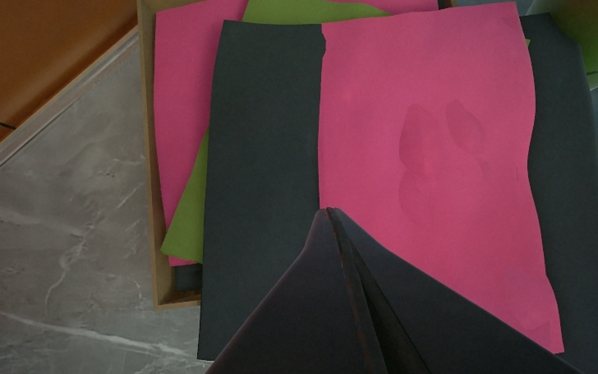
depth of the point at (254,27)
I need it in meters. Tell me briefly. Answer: Depth: 0.212 metres.
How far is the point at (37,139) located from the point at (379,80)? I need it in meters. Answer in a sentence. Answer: The distance is about 0.292 metres.
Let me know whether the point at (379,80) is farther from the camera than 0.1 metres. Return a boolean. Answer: True
